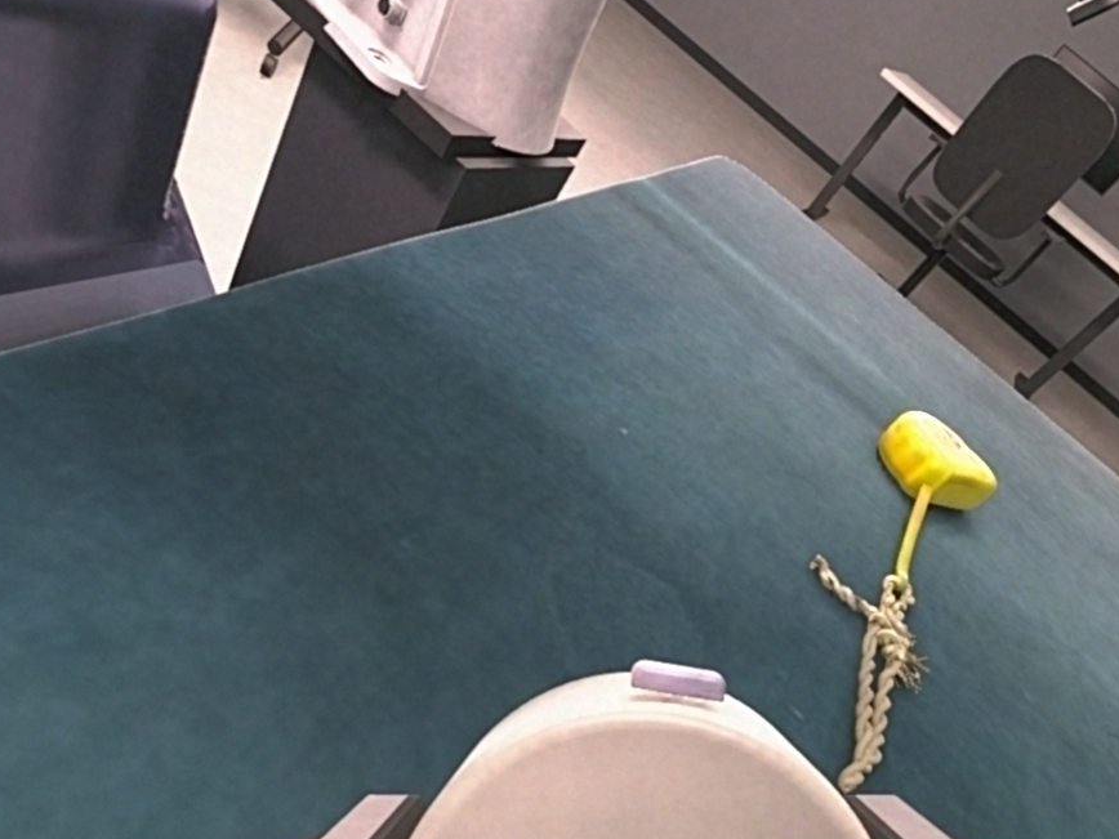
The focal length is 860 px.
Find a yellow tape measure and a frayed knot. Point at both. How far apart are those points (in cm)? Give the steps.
Yellow tape measure: at (949, 471), depth ≈ 55.5 cm
Frayed knot: at (877, 616), depth ≈ 42.7 cm
Gap in the image plane ≈ 11.8 cm
Depth gap = 55.5 − 42.7 = 12.8 cm
Distance = √(gap in the image plane² + depth gap²) = √(11.8² + 12.8²) = 17.4 cm
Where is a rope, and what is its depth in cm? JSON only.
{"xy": [866, 737], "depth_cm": 35.6}
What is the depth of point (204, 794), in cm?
20.7
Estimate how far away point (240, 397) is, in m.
0.300
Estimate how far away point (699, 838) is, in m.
0.087
